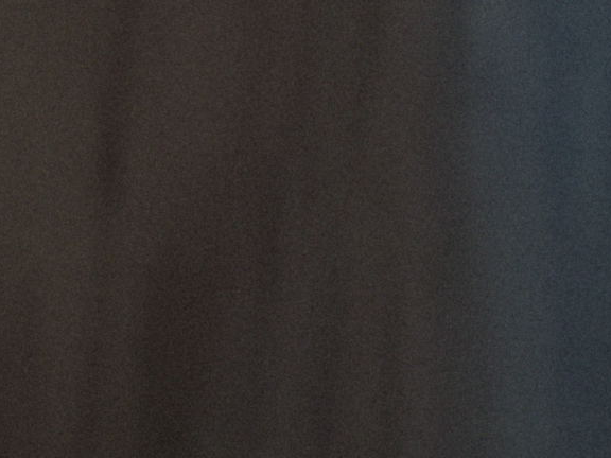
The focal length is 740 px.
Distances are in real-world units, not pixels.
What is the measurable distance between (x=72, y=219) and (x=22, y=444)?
2.0 cm

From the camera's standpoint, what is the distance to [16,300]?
6.2 centimetres

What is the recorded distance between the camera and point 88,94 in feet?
0.203

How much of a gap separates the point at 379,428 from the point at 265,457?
0.39 inches

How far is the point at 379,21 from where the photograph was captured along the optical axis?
0.063m

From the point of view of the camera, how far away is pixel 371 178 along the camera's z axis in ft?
0.206

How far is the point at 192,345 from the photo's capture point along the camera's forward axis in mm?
63

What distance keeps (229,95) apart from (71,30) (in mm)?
15

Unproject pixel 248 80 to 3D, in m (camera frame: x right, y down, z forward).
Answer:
(-0.005, -0.013, 0.062)

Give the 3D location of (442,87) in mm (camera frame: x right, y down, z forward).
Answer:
(12, -12, 63)

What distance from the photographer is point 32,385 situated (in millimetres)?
62

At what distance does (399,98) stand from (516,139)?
0.010m

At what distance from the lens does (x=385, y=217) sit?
6.3 centimetres

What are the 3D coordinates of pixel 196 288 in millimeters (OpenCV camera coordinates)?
(-9, 5, 63)

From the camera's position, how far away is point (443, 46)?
2.47 inches

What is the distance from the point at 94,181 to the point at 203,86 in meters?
0.012

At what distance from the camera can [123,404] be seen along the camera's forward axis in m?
0.063

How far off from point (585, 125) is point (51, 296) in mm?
47
